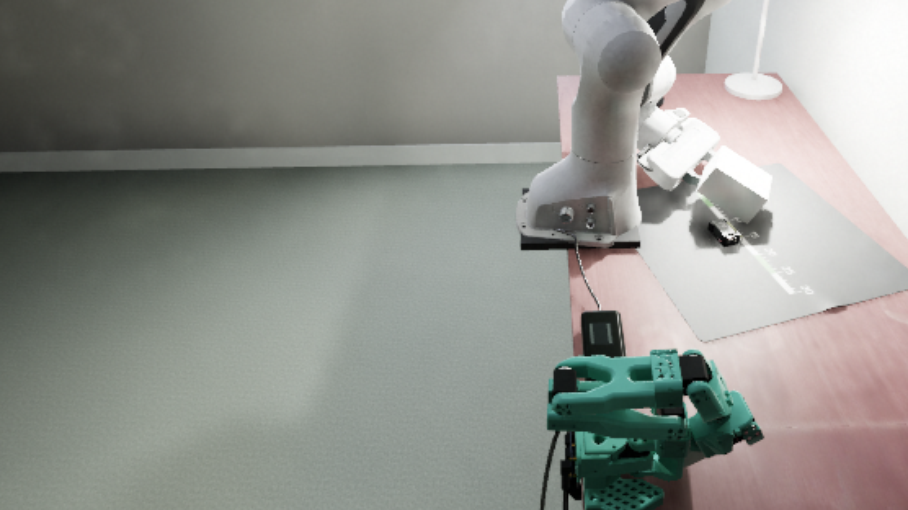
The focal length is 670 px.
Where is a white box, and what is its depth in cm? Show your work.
Location: (735, 187)
Endpoints: (705, 165), (765, 204)
Size in pixels = sqrt((765 - 705)^2 + (204 - 165)^2) = 72 px
Real size ≈ 13.0 cm
Depth = focal length * real size / size in pixels = 670 * 13.0 / 72 = 121.0 cm
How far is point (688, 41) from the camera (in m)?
2.609
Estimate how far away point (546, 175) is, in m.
1.155
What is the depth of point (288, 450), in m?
1.659
